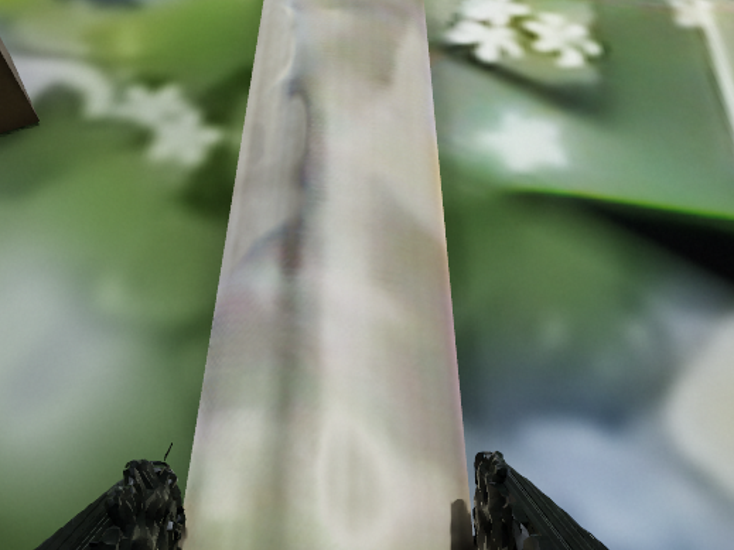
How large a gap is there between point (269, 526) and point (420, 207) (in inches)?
2.81

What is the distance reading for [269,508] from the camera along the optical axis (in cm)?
10.0

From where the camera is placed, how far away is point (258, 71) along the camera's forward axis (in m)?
0.170

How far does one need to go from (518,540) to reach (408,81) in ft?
0.396

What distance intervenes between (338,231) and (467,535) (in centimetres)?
6.2

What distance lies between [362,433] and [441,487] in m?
0.015

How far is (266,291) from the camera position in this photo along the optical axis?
12.5 cm

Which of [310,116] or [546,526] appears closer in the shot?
[546,526]

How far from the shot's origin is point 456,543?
0.328 feet

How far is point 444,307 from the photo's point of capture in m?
0.127

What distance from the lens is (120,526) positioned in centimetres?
7.5

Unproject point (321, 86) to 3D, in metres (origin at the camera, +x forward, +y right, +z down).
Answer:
(0.163, -0.011, -0.045)

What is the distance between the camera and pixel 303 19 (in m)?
0.181

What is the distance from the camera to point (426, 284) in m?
0.129

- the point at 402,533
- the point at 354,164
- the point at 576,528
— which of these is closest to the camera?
the point at 576,528

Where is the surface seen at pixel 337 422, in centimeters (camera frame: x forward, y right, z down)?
(10.9, -0.5, 2.4)

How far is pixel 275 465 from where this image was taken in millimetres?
104

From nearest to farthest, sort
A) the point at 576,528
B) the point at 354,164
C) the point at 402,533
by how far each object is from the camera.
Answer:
the point at 576,528 < the point at 402,533 < the point at 354,164

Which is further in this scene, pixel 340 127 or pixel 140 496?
pixel 340 127

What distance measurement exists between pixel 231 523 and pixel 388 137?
9.0 cm

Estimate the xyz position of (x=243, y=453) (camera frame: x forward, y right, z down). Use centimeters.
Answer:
(10.6, -1.9, 2.8)

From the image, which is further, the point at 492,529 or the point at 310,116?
the point at 310,116

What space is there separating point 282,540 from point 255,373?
2.9cm
